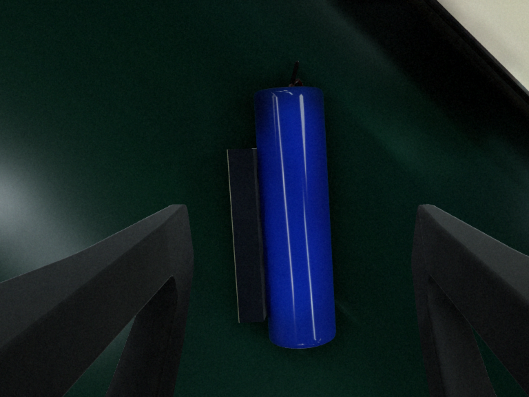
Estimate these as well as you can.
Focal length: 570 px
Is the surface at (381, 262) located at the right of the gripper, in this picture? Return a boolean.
true
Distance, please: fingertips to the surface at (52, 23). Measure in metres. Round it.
approximately 0.10 m
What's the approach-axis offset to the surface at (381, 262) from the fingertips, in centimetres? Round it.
approximately 4 cm
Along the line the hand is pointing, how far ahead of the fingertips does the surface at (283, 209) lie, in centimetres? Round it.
approximately 3 cm
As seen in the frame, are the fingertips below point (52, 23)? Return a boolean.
true
